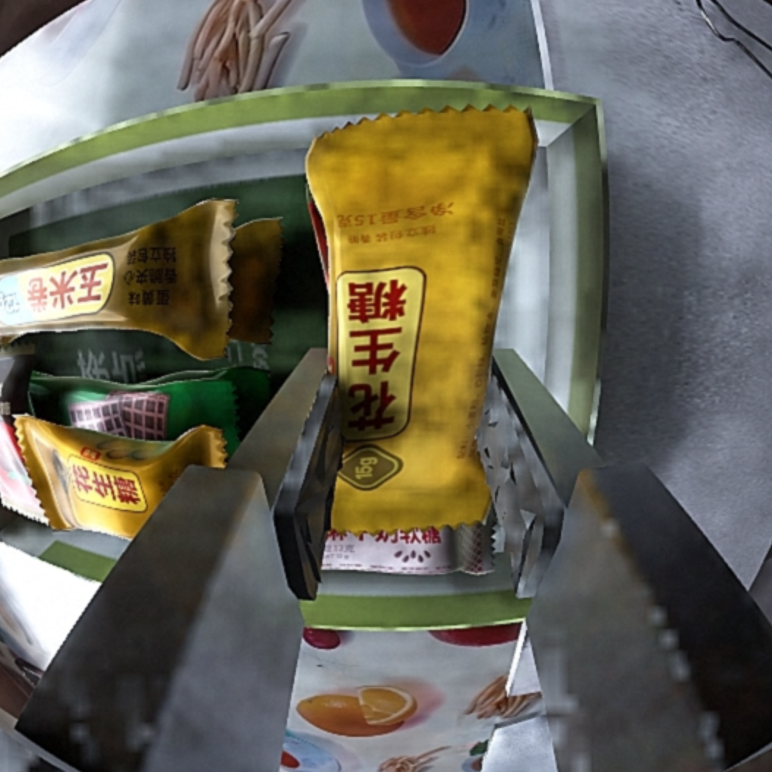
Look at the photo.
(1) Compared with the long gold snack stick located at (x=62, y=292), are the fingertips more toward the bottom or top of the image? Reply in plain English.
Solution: The fingertips are nearer the bottom of the image than the long gold snack stick located at (x=62, y=292).
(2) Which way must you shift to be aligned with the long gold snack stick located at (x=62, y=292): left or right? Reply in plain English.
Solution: Relative to the end effector, the long gold snack stick located at (x=62, y=292) falls on the left.
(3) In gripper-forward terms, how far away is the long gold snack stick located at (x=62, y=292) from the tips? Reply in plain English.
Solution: Along the tool axis, the long gold snack stick located at (x=62, y=292) sits beyond the tool tip by 1.3cm.
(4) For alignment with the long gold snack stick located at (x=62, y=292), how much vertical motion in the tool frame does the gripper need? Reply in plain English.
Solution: In tool coordinates, the vertical delta from the gripper's pointing axis to the long gold snack stick located at (x=62, y=292) is 1.9cm up.
